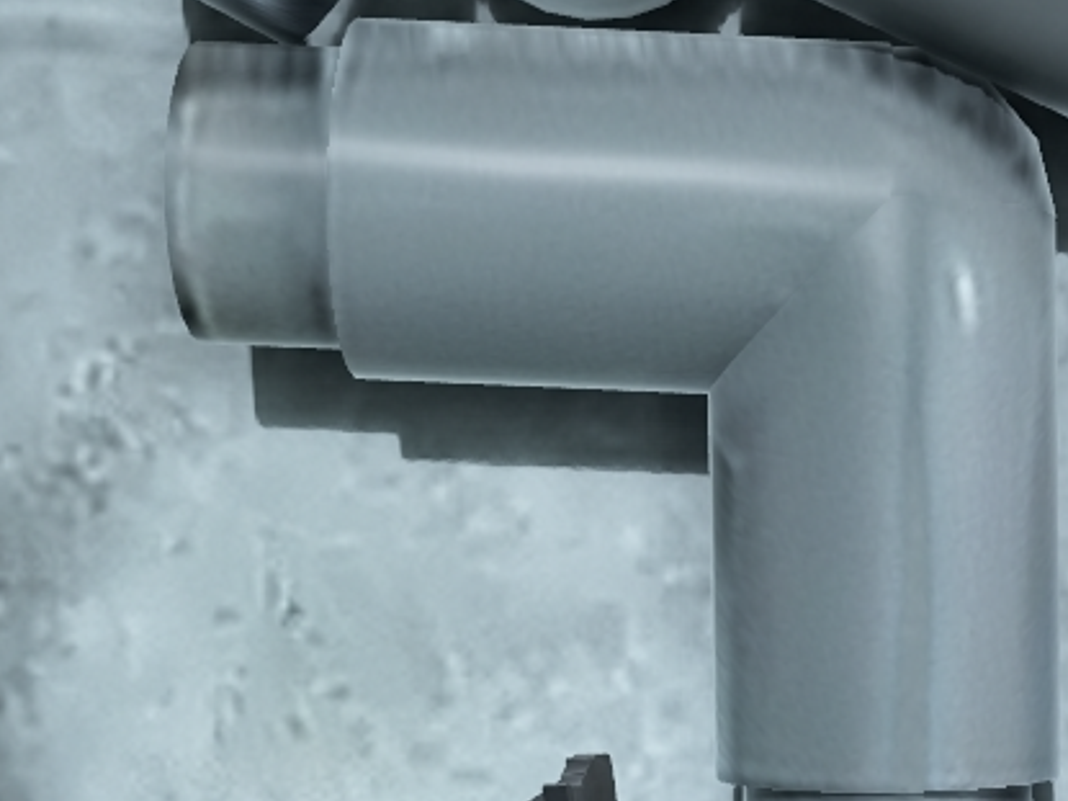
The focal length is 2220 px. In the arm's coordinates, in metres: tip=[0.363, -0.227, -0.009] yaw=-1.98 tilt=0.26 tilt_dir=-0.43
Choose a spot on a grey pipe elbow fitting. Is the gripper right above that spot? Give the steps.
Grey pipe elbow fitting: at (914, 397)
Going straight down, the gripper lands at: (918, 734)
Gap right in the picture ≈ 0.000 m
Gap up in the picture ≈ 0.024 m
Picture right, in the arm's axes = (cos(yaw), sin(yaw)) = (cos(-1.98), sin(-1.98)) = (-0.398, -0.917)
Picture up, in the arm's axes = (-sin(yaw), cos(yaw)) = (0.917, -0.398)
Move = gap right · picture right + gap up · picture up = 0.000 · (-0.398, -0.917) + 0.024 · (0.917, -0.398) = (0.022, -0.010) m
Target = tip + move = (0.363, -0.227) + (0.022, -0.010) = (0.385, -0.237) m
Length of the move = √(0.022² + (-0.010)²) = 0.024 m
Lined up (within 0.02 m)? 0.024 ≥ 0.02, so no
